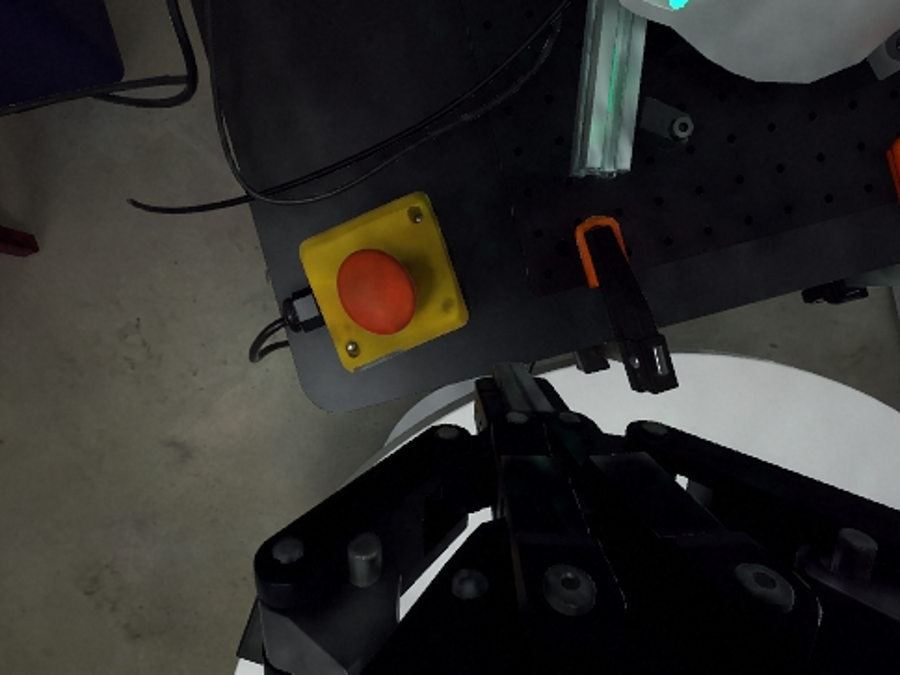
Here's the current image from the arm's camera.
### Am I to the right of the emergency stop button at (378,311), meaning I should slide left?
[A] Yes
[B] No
A

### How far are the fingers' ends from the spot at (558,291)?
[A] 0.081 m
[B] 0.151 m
B

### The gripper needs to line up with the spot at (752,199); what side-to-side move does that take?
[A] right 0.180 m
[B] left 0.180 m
A

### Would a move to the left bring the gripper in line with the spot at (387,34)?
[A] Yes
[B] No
A

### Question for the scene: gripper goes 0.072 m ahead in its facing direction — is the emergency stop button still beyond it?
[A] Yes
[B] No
B

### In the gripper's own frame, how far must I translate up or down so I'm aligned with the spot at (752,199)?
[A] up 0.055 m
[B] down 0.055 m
A

